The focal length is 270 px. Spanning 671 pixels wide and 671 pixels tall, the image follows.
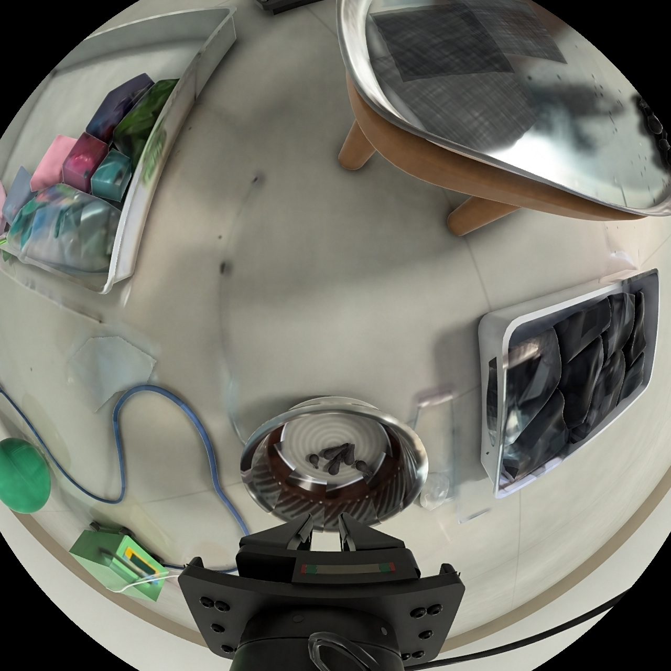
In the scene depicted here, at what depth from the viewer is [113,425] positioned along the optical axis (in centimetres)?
26.7

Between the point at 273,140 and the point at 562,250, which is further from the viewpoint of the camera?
the point at 562,250

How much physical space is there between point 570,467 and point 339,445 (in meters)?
0.443

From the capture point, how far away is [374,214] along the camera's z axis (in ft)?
0.710

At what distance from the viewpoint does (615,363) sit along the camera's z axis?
0.205 metres

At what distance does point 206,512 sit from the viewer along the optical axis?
31.5cm

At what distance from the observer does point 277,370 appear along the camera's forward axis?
0.253m

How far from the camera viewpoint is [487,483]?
0.304 m

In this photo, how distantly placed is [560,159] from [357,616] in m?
0.181

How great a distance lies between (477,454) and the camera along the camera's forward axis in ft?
0.941

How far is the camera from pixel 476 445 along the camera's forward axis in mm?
283

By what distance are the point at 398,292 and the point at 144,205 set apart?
10.29 inches

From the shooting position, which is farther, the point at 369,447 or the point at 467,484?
the point at 467,484

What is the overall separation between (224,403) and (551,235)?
40.8 cm

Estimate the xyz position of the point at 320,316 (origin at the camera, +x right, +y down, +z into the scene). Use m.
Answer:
(-0.014, -0.017, 0.240)

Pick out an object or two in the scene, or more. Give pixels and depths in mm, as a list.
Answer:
- translucent sheet [94, 378]: 255 mm

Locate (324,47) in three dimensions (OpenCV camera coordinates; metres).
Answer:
(-0.012, -0.302, 0.164)
